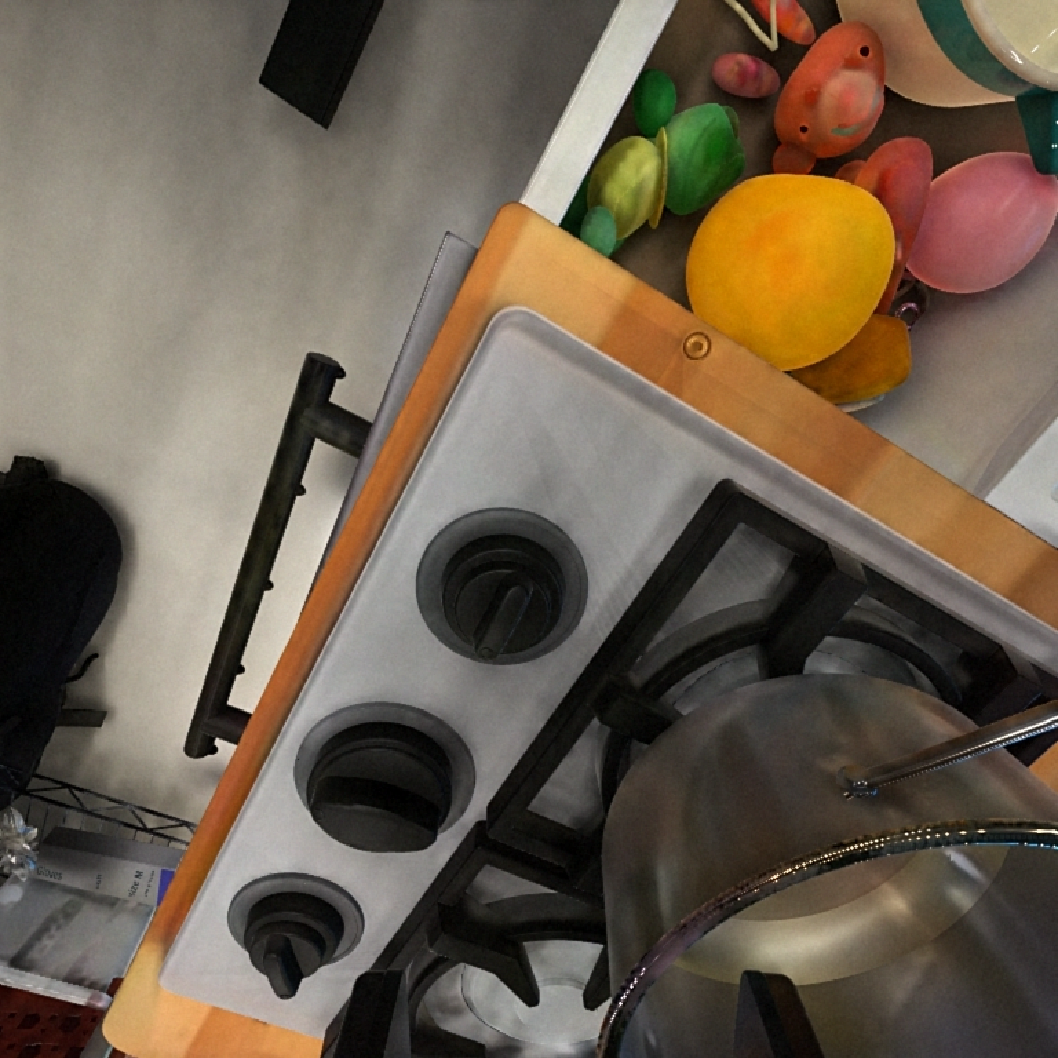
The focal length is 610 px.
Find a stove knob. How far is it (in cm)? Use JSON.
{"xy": [520, 579], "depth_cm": 15.4}
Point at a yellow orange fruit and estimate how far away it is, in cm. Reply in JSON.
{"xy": [751, 285], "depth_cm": 18.2}
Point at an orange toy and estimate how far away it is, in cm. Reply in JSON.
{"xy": [832, 110], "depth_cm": 19.0}
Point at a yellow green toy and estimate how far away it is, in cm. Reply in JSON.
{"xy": [615, 201], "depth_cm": 19.0}
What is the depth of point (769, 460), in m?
0.162
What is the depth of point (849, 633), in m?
0.166
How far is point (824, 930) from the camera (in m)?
0.196
